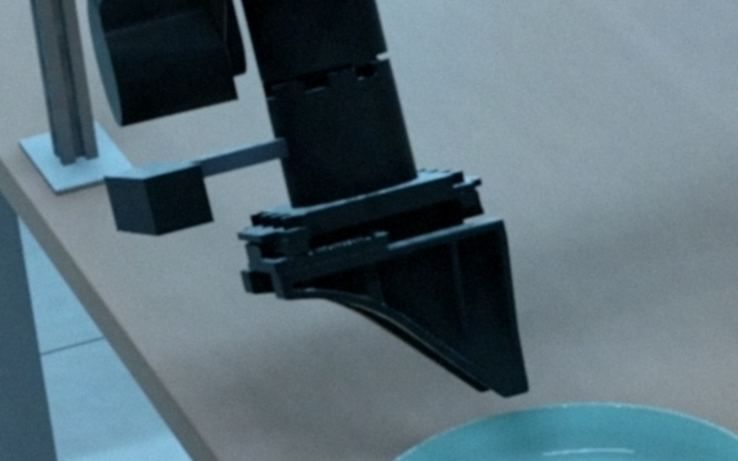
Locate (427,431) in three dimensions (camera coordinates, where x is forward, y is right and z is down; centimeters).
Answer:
(170.8, 2.6, 9.1)

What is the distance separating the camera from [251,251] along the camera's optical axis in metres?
1.642

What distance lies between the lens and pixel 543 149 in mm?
1952

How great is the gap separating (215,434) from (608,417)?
184 mm

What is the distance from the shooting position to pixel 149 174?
159.0 cm

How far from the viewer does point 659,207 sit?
6.169ft

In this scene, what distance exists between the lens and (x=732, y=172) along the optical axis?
1.906m

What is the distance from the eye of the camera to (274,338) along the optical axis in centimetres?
180.0

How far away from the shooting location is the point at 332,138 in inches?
63.62

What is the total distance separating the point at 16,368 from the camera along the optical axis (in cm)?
241.3

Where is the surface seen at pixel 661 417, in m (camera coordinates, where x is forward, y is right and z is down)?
(1.658, 0.127, 0.082)

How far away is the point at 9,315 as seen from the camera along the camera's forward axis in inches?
94.33

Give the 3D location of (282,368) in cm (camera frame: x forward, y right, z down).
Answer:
(177.4, -4.0, 6.5)

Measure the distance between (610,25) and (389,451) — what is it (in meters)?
0.455

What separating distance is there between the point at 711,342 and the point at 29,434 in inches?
30.80

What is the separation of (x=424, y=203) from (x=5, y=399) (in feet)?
2.792
